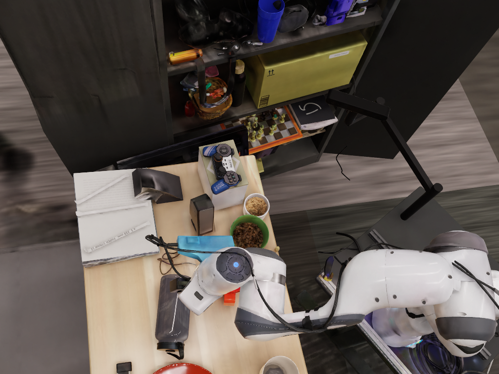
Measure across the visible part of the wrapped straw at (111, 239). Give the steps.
Physical span ≈ 20.0 cm
Edges: (84, 250), (150, 224)
Span in the image = sqrt((150 - 84)^2 + (250 - 224)^2) = 71 px
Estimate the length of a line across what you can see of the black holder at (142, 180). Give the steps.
Physical span ≈ 11.1 cm
Edges: (155, 169), (159, 203)
Span in the image = sqrt((159 - 155)^2 + (203 - 169)^2) = 34 px
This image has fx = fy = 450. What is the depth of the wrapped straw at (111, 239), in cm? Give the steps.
Distance from the camera = focal length * physical span / span in the image = 450 * 20.0 / 71 = 126.8 cm
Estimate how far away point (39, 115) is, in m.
1.484
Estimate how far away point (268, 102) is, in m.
1.930
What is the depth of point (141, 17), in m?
1.187
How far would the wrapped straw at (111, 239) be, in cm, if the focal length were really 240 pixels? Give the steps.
Distance from the camera = focal length * physical span / span in the image = 240 * 20.0 / 71 = 67.6 cm
